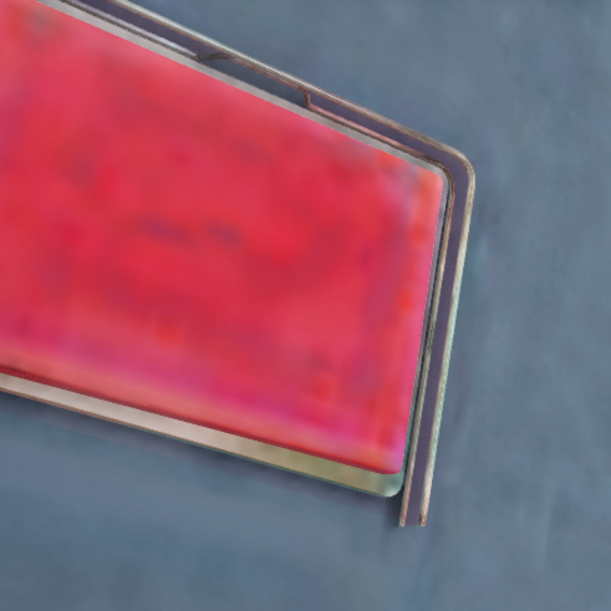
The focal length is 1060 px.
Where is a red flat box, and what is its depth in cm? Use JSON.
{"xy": [70, 168], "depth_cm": 20.1}
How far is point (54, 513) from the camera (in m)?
0.199
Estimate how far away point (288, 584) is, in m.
0.221
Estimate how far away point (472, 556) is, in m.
0.244
